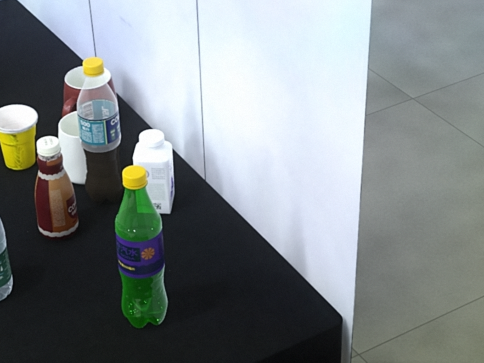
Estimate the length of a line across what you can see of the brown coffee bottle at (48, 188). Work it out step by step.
True size ~ 5.6 cm
Opposite edges: (35, 190), (72, 185)
Size in the image = sqrt((72 - 35)**2 + (190 - 185)**2) = 37 px
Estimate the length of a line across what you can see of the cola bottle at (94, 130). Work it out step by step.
True size ~ 6.2 cm
Opposite edges: (79, 132), (120, 128)
Size in the image = sqrt((120 - 79)**2 + (132 - 128)**2) = 41 px
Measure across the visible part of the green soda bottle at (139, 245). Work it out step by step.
True size ~ 6.1 cm
Opposite edges: (116, 248), (163, 244)
Size in the image = sqrt((163 - 116)**2 + (248 - 244)**2) = 47 px
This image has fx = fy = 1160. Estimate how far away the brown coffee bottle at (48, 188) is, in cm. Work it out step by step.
Distance = focal length * true size / size in the image = 1160 * 5.6 / 37 = 175.6 cm
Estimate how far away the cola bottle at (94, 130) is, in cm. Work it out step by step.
Distance = focal length * true size / size in the image = 1160 * 6.2 / 41 = 175.4 cm
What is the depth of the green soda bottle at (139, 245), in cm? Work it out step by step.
Distance = focal length * true size / size in the image = 1160 * 6.1 / 47 = 150.6 cm
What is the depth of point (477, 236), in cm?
294.4
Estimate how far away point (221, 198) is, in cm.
182.9
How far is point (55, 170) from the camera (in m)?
1.688
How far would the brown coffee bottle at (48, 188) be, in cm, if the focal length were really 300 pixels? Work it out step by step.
Distance = focal length * true size / size in the image = 300 * 5.6 / 37 = 45.4 cm
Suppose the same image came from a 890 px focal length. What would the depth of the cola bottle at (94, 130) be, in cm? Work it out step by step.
Distance = focal length * true size / size in the image = 890 * 6.2 / 41 = 134.6 cm
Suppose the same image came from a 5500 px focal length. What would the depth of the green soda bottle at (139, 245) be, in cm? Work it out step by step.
Distance = focal length * true size / size in the image = 5500 * 6.1 / 47 = 713.8 cm
